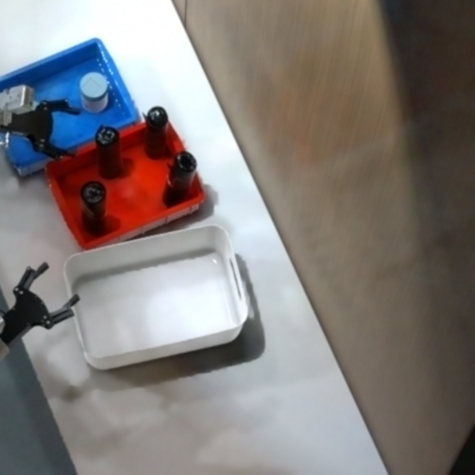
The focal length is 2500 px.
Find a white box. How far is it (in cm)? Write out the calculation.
Location: (161, 316)
Edge pixels: (143, 238), (169, 354)
Apparent size = √((169 - 143)² + (354 - 238)²) = 119 px
Physical size ≈ 21.1 cm
Depth = focal length · physical size / apparent size = 2500 · 21.1 / 119 = 443.3 cm
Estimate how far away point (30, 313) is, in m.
4.231
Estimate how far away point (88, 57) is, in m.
4.637
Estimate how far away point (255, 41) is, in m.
4.088
